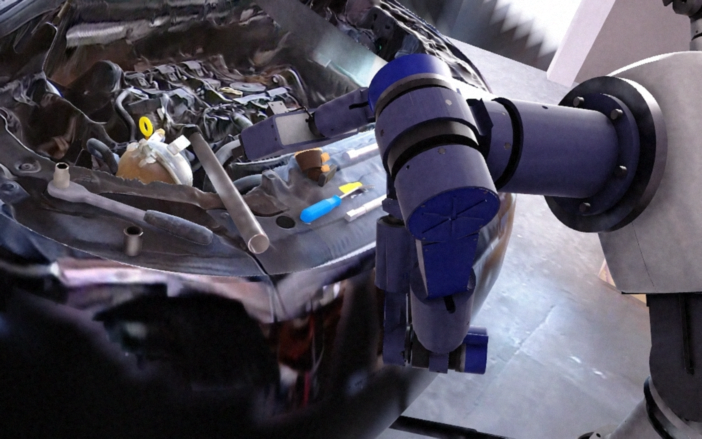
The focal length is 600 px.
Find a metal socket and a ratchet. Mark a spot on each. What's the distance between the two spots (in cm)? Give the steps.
Metal socket: at (131, 234), depth ≈ 84.9 cm
Ratchet: at (77, 190), depth ≈ 91.1 cm
Difference in the image plane ≈ 12.6 cm
Depth difference = 91.1 - 84.9 = 6.2 cm
Total distance = √(difference in the image plane² + depth difference²) = √(12.6² + 6.2²) = 14.0 cm
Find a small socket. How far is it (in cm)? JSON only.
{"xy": [60, 171], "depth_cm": 88.3}
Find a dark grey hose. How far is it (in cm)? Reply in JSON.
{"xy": [111, 160], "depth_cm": 111.6}
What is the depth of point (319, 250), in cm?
103.4
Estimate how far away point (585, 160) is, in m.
0.58
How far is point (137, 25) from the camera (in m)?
1.54
